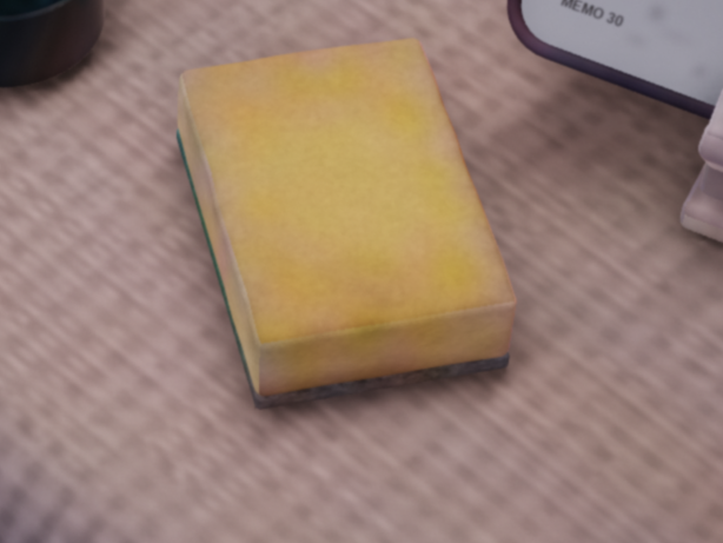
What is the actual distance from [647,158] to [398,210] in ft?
0.31

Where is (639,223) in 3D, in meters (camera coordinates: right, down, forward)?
(0.078, -0.014, 0.820)

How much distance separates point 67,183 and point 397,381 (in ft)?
0.38

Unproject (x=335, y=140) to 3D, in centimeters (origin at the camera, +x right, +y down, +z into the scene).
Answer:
(-0.7, -3.6, 79.3)

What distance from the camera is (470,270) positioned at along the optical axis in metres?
0.77

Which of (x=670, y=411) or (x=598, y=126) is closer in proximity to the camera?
(x=670, y=411)

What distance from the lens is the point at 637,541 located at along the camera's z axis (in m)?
0.75

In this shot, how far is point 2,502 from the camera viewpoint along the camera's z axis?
0.76 metres

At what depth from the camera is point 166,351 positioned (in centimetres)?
78.1

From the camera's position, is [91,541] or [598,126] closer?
[91,541]

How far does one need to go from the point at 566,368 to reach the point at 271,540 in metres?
0.10

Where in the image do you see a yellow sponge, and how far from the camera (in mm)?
(351,186), 783 mm

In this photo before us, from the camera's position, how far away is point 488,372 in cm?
78.3

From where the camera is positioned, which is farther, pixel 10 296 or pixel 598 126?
pixel 598 126

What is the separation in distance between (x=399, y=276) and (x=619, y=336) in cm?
6.9

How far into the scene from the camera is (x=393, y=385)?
77.6 centimetres

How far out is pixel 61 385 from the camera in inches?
30.37

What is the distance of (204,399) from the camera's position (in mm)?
771
